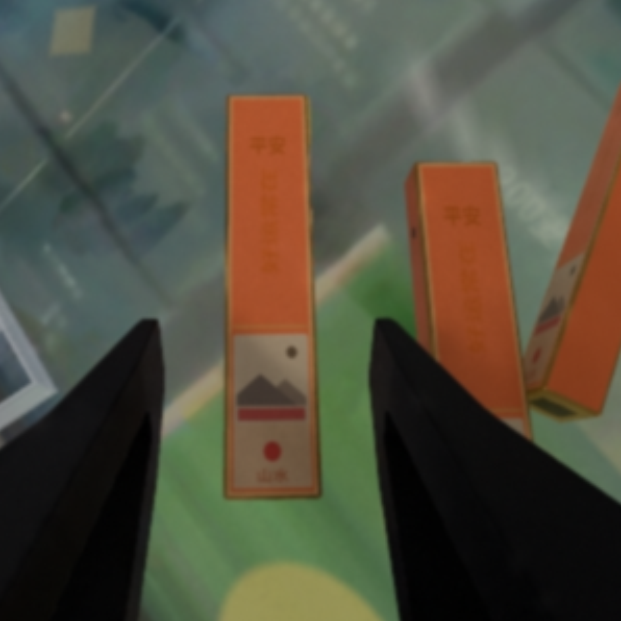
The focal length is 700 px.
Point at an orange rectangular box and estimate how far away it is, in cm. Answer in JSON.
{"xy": [259, 359], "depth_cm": 13.2}
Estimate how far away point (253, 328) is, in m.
0.13
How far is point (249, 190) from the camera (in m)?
0.14
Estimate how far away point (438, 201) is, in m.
0.14
